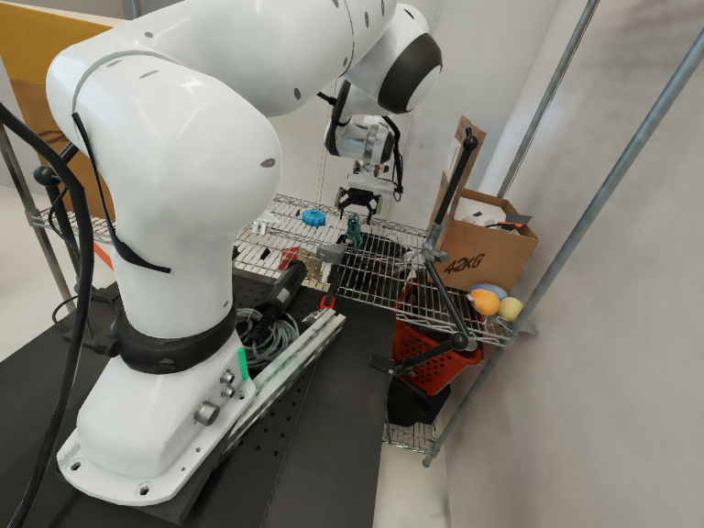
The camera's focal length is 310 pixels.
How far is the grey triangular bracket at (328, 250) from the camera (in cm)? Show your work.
Real span ~ 8.4 cm
Edges: (316, 247), (343, 254)
Span in pixels = sqrt((343 - 316)**2 + (254 - 247)**2) = 28 px
Depth = focal length * real span / span in pixels = 310 * 8.4 / 28 = 93.0 cm
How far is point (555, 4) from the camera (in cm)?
125.3
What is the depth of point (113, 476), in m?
0.327
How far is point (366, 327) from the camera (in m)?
0.685
